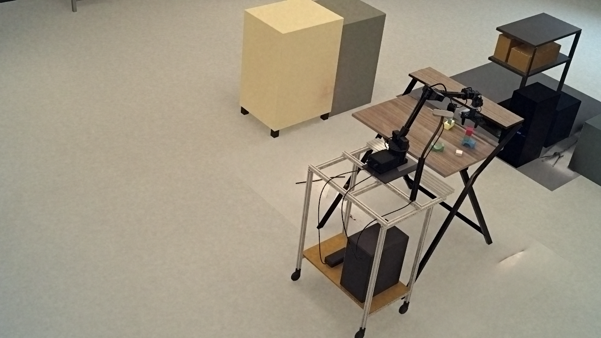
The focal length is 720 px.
> Say whether the point at <404, 307> sits closer to the lens than the point at <550, 21> does. (Y/N)
Y
> Range to the point at <466, 99>?
10.9 feet or so.
> At what distance from the camera does the point at <404, 247> appear?
The camera is 10.9 feet from the point at <404, 247>.
> What's the distance from my viewpoint to the point at <430, 163>?
Somewhere near 11.1 feet.
> I need to know if the point at <391, 258> is closer than 20 feet to the camera. (Y/N)
Y
> What's the depth to the point at <363, 286>?
Roughly 10.8 feet from the viewpoint.
